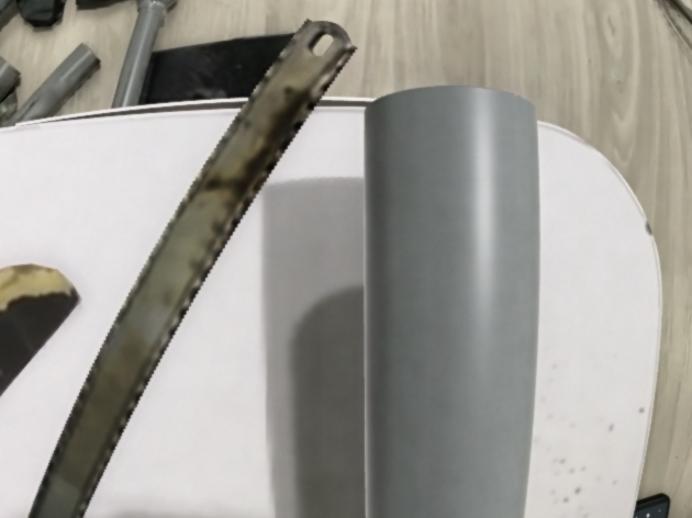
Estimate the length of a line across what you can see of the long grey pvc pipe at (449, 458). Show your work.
Real size: about 3.1 cm
Edge pixels: (364, 458), (530, 458)
Size in pixels = 530 - 364 = 166 px
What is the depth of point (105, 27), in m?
0.364
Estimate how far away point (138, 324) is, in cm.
14.2
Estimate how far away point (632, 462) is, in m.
0.170
